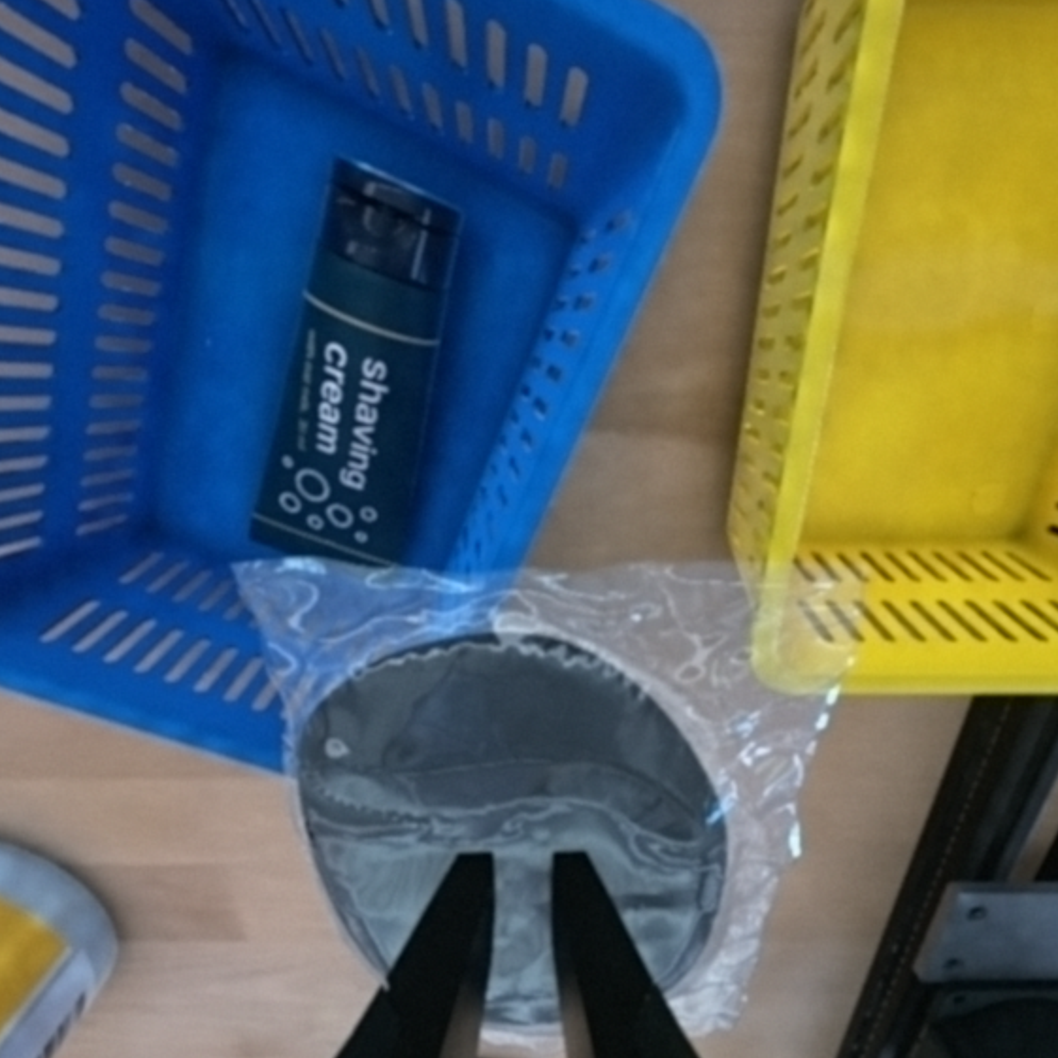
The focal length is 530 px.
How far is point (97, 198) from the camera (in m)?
0.106
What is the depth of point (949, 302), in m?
0.135
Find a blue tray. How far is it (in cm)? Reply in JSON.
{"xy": [225, 259], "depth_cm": 13.2}
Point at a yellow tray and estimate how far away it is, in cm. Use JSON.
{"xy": [930, 408], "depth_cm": 14.5}
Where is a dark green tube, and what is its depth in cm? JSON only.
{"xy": [314, 461], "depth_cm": 13.7}
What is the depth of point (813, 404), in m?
0.090
